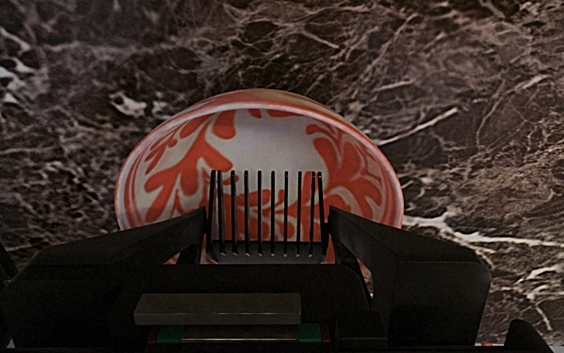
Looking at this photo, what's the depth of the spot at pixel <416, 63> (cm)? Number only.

18.0

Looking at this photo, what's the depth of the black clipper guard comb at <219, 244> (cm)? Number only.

15.2

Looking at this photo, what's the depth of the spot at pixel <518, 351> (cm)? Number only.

6.3

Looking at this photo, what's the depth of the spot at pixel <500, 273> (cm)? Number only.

28.1

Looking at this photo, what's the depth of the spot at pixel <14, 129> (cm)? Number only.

20.4

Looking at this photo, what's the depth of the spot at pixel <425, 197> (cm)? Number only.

23.3

